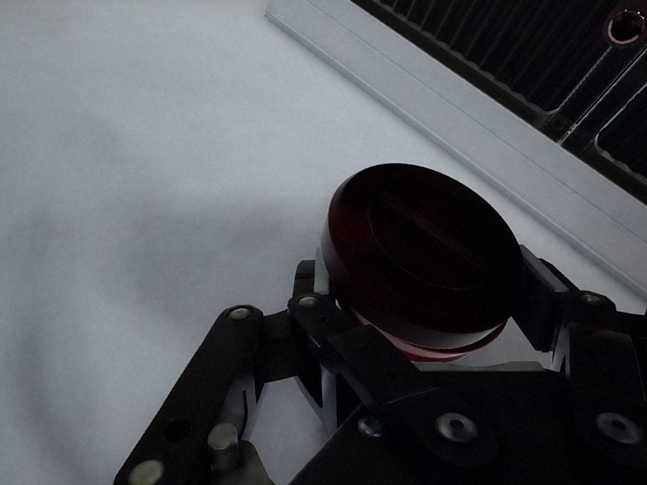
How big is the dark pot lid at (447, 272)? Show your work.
Real size: about 6.3 cm
Opposite edges: (330, 202), (514, 312)
Apparent size = sqrt((514 - 330)^2 + (312 - 202)^2) = 214 px
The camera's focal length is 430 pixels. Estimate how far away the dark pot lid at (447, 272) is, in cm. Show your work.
Depth = focal length * real size / apparent size = 430 * 6.3 / 214 = 12.7 cm
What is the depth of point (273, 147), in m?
0.246
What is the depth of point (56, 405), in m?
0.136
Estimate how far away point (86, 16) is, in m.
0.268
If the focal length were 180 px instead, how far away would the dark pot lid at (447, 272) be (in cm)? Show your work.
Depth = focal length * real size / apparent size = 180 * 6.3 / 214 = 5.3 cm
